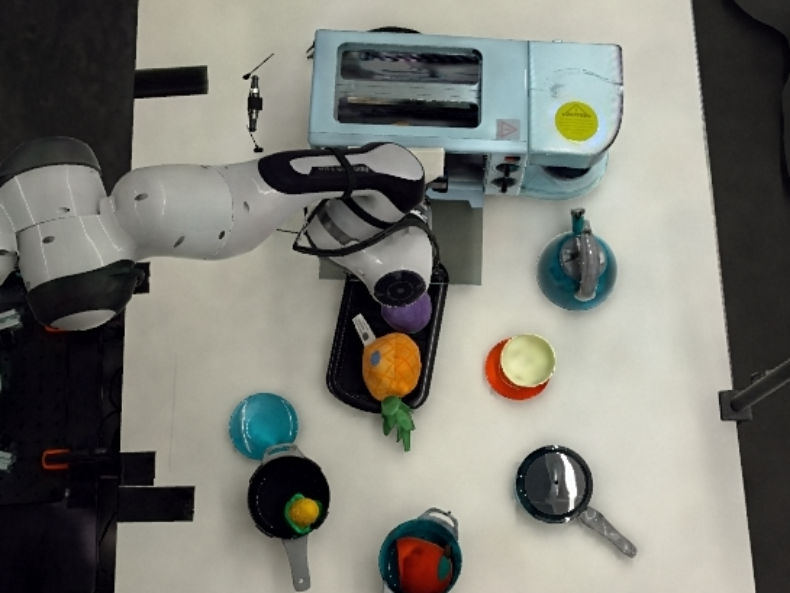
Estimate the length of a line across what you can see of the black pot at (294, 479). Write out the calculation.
Real size ≈ 10.7 cm
Edge pixels: (247, 505), (321, 524)
Size in the image = √((321 − 247)² + (524 − 505)²) = 76 px
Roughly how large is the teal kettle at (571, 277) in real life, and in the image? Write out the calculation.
Real size ≈ 12.4 cm
Edge pixels: (553, 303), (600, 238)
Size in the image = √((600 − 553)² + (303 − 238)²) = 80 px
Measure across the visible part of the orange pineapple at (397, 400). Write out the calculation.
Real size ≈ 17.3 cm
Edge pixels: (385, 334), (407, 451)
Size in the image = √((407 − 385)² + (451 − 334)²) = 119 px
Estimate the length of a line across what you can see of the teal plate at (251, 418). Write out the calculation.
Real size ≈ 9.9 cm
Edge pixels: (232, 441), (292, 407)
Size in the image = √((292 − 232)² + (441 − 407)²) = 69 px
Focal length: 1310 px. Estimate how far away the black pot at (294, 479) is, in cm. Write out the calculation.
Distance from the camera = focal length × real size / size in the image = 1310 × 10.7 / 76 = 184.4 cm
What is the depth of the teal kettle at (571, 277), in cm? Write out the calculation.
Distance from the camera = focal length × real size / size in the image = 1310 × 12.4 / 80 = 203.1 cm
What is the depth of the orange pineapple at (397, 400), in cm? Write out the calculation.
Distance from the camera = focal length × real size / size in the image = 1310 × 17.3 / 119 = 190.4 cm
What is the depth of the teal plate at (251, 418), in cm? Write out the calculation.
Distance from the camera = focal length × real size / size in the image = 1310 × 9.9 / 69 = 188.0 cm
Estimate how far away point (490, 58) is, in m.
1.921
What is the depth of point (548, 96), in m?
1.905
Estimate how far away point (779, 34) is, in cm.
309.3
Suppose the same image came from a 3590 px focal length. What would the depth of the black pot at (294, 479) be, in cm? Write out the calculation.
Distance from the camera = focal length × real size / size in the image = 3590 × 10.7 / 76 = 505.4 cm
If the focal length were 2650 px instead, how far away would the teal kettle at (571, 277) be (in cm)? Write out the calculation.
Distance from the camera = focal length × real size / size in the image = 2650 × 12.4 / 80 = 410.8 cm
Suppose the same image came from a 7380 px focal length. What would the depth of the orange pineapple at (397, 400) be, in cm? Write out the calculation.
Distance from the camera = focal length × real size / size in the image = 7380 × 17.3 / 119 = 1072.9 cm
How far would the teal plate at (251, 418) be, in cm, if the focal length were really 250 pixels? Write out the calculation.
Distance from the camera = focal length × real size / size in the image = 250 × 9.9 / 69 = 35.9 cm
